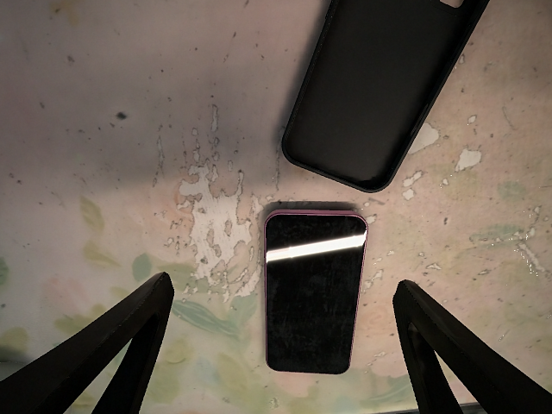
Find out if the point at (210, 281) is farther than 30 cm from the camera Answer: No.
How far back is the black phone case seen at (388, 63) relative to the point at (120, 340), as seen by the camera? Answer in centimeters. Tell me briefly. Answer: Just about 7.1 cm.
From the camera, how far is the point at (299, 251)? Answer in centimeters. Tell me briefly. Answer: 17.2 cm or so.
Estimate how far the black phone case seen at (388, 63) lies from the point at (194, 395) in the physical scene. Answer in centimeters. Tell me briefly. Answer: Just about 31.8 cm.
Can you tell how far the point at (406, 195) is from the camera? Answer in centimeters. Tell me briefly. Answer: 16.8 cm.
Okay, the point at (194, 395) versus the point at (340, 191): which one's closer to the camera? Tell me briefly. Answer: The point at (340, 191) is closer.
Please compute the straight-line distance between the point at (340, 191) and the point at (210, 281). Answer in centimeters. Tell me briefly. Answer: ~12.3 cm
